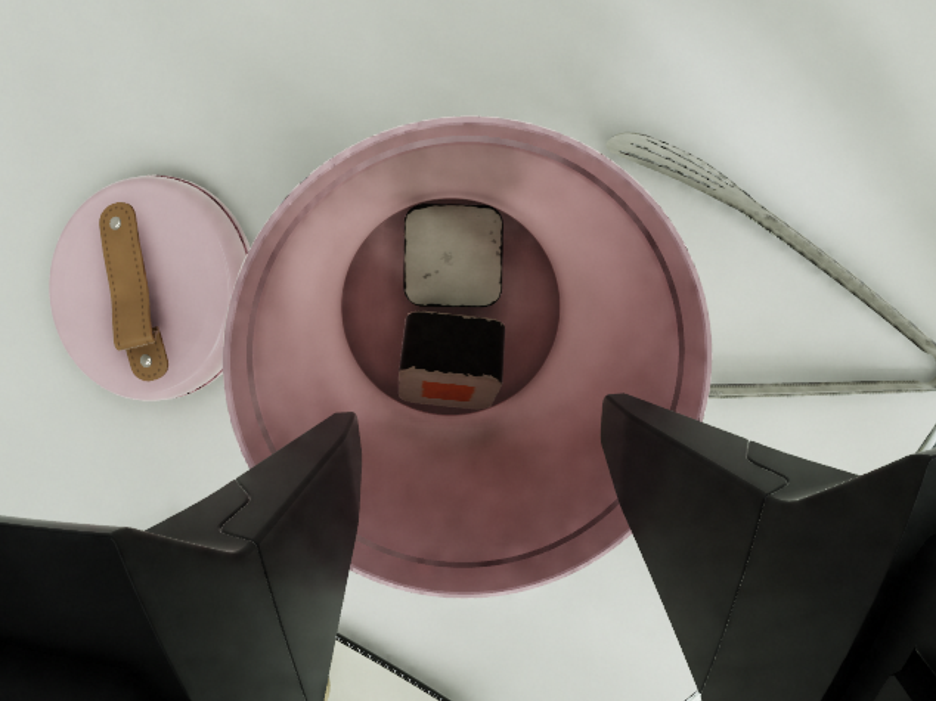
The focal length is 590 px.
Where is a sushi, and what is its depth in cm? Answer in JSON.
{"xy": [459, 251], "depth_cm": 23.2}
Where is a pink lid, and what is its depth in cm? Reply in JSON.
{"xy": [115, 298], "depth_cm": 23.9}
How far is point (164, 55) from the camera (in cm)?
25.4
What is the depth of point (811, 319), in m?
0.27
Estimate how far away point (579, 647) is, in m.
0.29
